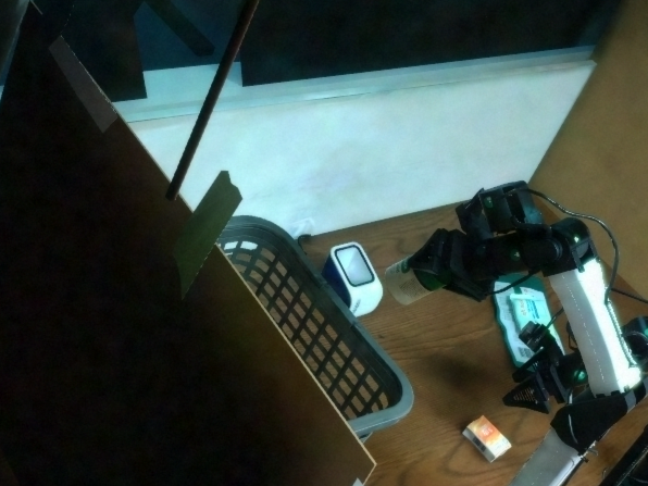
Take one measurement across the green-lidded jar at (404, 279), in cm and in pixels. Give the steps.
Physical size ≈ 6.4 cm
Edges: (396, 263), (416, 300)
Size in the image = sqrt((416 - 396)^2 + (300 - 263)^2) = 42 px
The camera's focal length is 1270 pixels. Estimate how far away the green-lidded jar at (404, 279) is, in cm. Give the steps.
Distance = focal length * physical size / size in the image = 1270 * 6.4 / 42 = 193.5 cm
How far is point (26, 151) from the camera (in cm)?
176.5
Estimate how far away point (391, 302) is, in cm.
253.5
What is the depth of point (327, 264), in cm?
244.0
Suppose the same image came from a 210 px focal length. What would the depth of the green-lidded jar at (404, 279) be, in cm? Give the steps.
Distance = focal length * physical size / size in the image = 210 * 6.4 / 42 = 32.0 cm
